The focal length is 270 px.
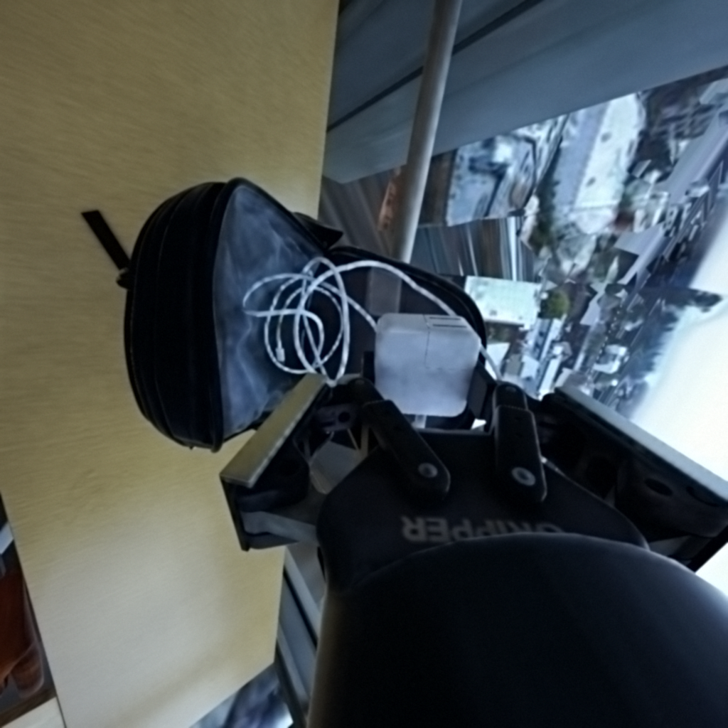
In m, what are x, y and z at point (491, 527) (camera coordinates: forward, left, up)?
(0.065, -0.031, -0.040)

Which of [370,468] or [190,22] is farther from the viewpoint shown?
[190,22]

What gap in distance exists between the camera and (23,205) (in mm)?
318

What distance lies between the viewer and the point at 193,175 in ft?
1.322

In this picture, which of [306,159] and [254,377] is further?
[306,159]

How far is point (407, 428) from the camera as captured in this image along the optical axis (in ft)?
0.286

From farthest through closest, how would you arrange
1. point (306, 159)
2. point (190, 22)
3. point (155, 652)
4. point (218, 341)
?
1. point (155, 652)
2. point (306, 159)
3. point (190, 22)
4. point (218, 341)

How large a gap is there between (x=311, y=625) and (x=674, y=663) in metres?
1.669

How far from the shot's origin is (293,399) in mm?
97

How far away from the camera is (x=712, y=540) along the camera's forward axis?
0.234 ft

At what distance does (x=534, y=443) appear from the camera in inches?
3.26

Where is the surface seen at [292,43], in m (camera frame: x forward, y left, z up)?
(0.426, 0.114, 0.511)

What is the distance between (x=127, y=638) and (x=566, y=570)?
0.952 metres

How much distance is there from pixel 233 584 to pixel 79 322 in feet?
2.395

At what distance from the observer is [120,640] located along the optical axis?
568 millimetres

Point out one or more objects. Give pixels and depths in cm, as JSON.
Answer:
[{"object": "white charger adapter", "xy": [406, 355], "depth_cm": 14.4}, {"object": "white charging cable", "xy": [279, 355], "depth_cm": 35.6}]

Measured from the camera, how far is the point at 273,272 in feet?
0.946

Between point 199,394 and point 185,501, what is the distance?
506mm
